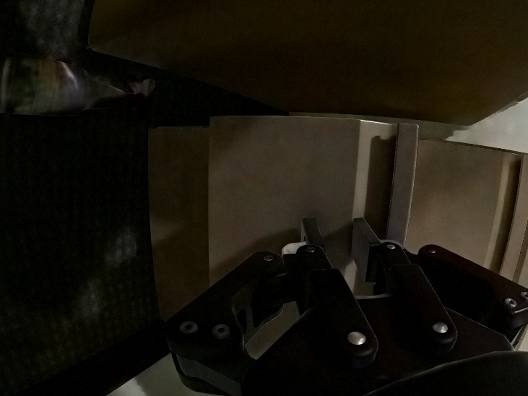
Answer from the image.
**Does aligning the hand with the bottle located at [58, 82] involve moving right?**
Nope

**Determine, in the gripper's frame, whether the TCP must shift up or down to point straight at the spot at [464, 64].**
Up

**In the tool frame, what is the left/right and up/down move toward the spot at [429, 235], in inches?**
5.8 in to the right; 2.7 in down

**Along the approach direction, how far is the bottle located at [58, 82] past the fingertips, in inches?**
8.7 in

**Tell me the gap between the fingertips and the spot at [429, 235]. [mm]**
207 mm

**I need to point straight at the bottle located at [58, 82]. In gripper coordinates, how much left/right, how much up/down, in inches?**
14.0 in to the left; 5.2 in up

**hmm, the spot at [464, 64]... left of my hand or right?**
Right

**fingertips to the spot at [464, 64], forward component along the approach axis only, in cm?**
16.8 cm

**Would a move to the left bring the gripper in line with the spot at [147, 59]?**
Yep

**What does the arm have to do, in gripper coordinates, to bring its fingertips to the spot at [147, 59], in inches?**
8.9 in to the left; 5.9 in up; 11.0 in forward

